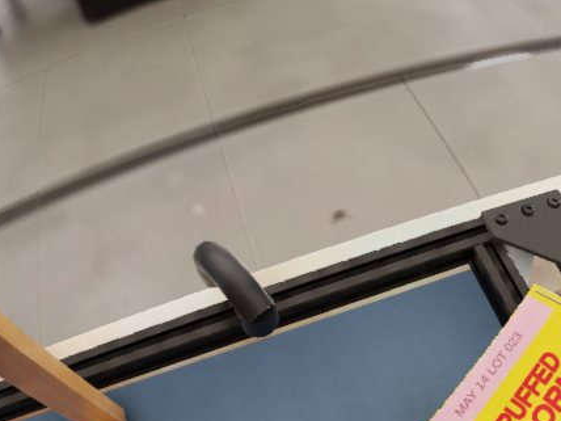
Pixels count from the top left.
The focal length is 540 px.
The spot at pixel (311,340) is at a depth of 31 centimeters.
The real-world distance between the spot at pixel (374,344) and the spot at pixel (203,298) is approximately 11 centimeters.
Along the camera's viewing axis, the spot at pixel (264,370) is 31 centimeters out.
